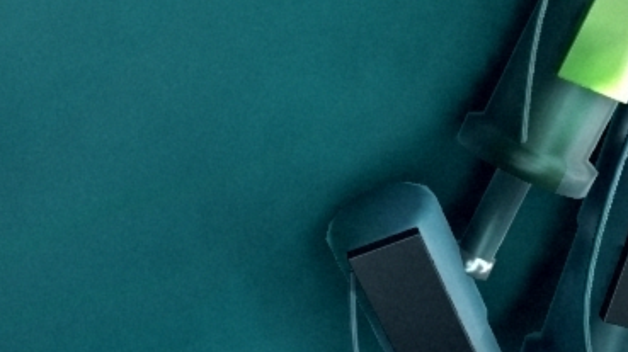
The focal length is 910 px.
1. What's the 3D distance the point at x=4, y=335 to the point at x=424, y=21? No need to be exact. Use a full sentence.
A straight line from the point at x=4, y=335 to the point at x=424, y=21 would be 12 centimeters long.
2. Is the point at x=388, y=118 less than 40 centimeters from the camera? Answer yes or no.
Yes.
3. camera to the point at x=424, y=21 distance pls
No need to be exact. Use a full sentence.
Looking through the camera, the point at x=424, y=21 is about 20 centimeters away.
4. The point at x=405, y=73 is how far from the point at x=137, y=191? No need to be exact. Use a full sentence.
Going straight from the point at x=137, y=191 to the point at x=405, y=73 covers 6 centimeters.
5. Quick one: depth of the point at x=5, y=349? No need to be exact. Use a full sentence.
The point at x=5, y=349 lies at roughly 21 centimeters from the camera.
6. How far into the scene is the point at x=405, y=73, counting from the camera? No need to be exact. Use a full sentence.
The point at x=405, y=73 lies at roughly 20 centimeters from the camera.
